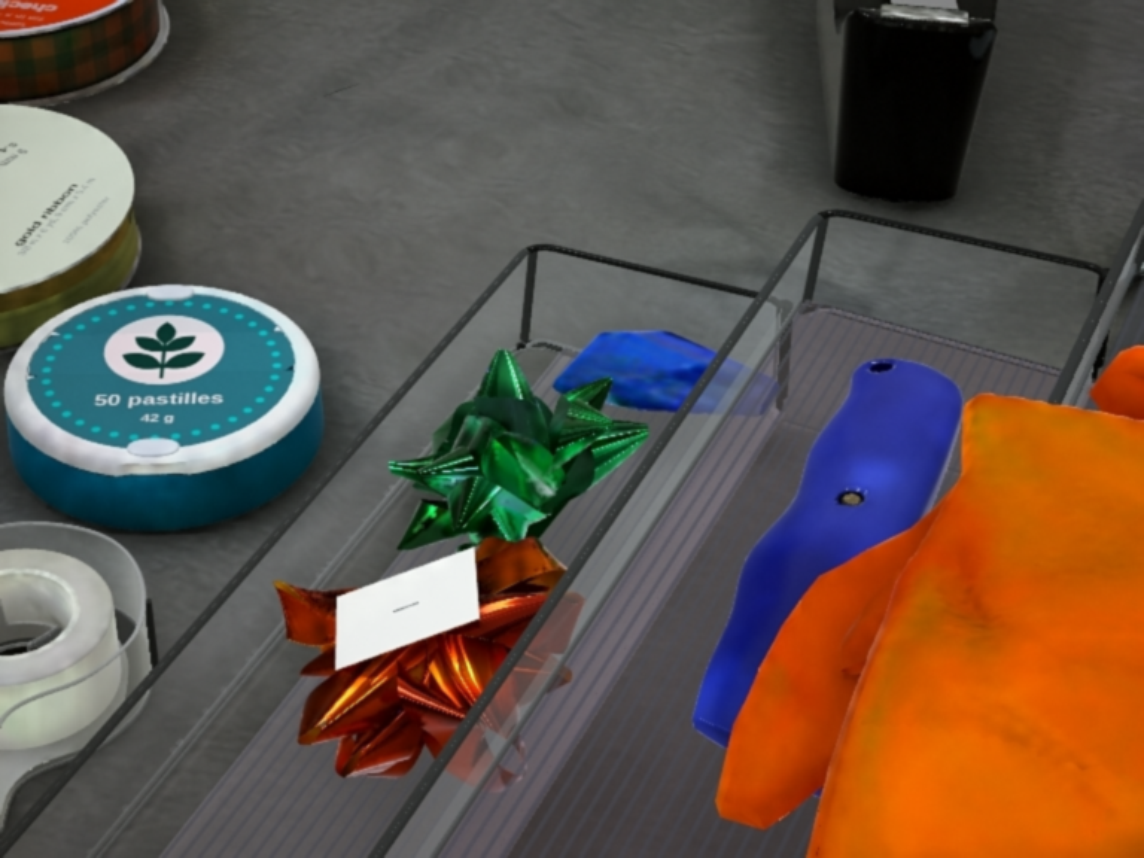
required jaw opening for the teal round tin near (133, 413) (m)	0.076
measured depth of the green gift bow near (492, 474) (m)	0.497
